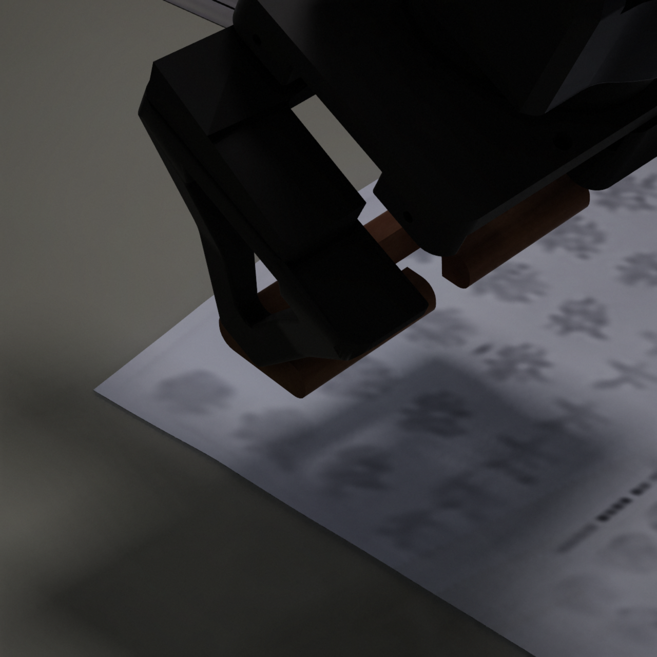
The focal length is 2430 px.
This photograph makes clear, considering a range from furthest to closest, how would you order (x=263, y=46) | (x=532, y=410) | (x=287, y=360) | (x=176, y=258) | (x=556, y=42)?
(x=176, y=258) → (x=532, y=410) → (x=287, y=360) → (x=263, y=46) → (x=556, y=42)

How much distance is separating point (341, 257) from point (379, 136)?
1.19 inches

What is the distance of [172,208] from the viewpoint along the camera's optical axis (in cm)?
67.2

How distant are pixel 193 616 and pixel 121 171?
0.19 meters

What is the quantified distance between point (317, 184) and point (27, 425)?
15.9cm

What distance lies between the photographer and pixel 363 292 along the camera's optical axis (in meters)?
0.46

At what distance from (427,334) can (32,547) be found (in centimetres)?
12.3

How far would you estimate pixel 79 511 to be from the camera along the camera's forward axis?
0.57 meters

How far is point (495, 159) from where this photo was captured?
0.45 metres

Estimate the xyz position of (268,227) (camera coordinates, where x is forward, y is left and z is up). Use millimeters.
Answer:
(455, 11, 19)

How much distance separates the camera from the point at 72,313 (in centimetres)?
63.2

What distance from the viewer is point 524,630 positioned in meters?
0.53

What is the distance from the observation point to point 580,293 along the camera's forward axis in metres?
0.64

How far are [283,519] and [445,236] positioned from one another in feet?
0.46

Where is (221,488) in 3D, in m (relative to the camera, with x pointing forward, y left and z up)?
(0.574, 0.025, -0.038)

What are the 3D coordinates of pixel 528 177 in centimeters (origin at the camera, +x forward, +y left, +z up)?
(44.7, -3.7, 2.8)

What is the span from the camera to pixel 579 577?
54.7 cm

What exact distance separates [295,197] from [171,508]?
13.2 centimetres

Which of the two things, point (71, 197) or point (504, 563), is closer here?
point (504, 563)

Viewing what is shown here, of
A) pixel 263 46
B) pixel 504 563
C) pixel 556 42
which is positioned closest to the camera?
pixel 556 42

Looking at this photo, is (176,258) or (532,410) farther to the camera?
(176,258)

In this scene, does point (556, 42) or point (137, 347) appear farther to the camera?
point (137, 347)

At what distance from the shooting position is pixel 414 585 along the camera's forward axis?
547mm
